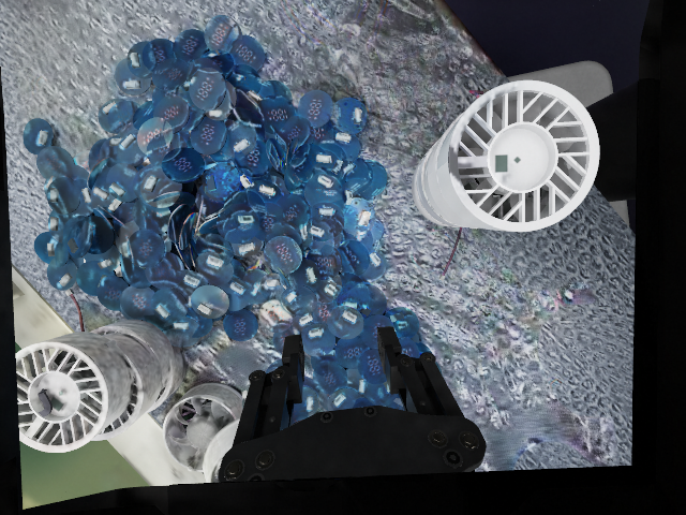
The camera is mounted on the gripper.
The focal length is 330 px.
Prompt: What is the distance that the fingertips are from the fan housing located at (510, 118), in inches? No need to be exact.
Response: From the fingertips, the distance to the fan housing located at (510, 118) comes to 6 inches.

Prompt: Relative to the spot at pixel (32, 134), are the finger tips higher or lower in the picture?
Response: The finger tips are lower in the picture.

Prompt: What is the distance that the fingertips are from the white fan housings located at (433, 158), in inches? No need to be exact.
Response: From the fingertips, the distance to the white fan housings located at (433, 158) comes to 5 inches.

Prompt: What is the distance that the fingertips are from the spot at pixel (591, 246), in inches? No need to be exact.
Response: From the fingertips, the distance to the spot at pixel (591, 246) comes to 10 inches.

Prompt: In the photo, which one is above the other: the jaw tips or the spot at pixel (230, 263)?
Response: The spot at pixel (230, 263) appears above the jaw tips in the photo.

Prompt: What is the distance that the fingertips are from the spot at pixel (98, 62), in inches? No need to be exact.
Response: From the fingertips, the distance to the spot at pixel (98, 62) comes to 13 inches.

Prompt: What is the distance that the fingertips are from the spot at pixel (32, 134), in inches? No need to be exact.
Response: From the fingertips, the distance to the spot at pixel (32, 134) comes to 14 inches.

